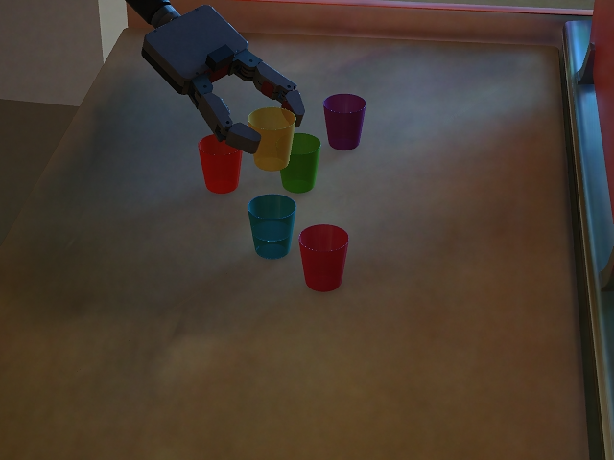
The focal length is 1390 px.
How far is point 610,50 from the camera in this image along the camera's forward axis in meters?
2.360

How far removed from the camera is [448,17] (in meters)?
2.925

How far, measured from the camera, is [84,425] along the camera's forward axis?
1.887 meters

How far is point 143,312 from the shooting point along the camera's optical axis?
82.96 inches

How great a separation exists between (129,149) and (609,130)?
2.809 feet

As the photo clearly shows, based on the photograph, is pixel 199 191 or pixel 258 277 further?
pixel 199 191

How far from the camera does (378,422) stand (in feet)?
6.208

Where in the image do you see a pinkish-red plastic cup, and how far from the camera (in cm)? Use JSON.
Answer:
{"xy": [325, 266], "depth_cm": 211.3}

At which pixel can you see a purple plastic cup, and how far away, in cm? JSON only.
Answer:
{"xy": [348, 121], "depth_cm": 248.5}

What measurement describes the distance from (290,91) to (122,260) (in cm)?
38.6

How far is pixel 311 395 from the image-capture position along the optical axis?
1941 mm

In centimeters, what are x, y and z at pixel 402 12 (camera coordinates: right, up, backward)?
(20.1, 45.7, -293.1)

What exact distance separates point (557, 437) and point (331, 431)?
0.303m

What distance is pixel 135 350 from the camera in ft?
6.655

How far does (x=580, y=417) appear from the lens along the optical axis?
1900 mm

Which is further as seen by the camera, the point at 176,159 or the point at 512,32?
the point at 512,32

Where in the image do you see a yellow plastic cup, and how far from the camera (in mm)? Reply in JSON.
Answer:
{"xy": [271, 119], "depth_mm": 2275}

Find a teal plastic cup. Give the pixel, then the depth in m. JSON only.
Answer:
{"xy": [271, 220], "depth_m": 2.173}

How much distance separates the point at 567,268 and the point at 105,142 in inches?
35.01

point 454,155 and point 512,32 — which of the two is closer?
point 454,155

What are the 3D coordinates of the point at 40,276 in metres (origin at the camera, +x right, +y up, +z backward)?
(-0.419, -0.073, -2.190)
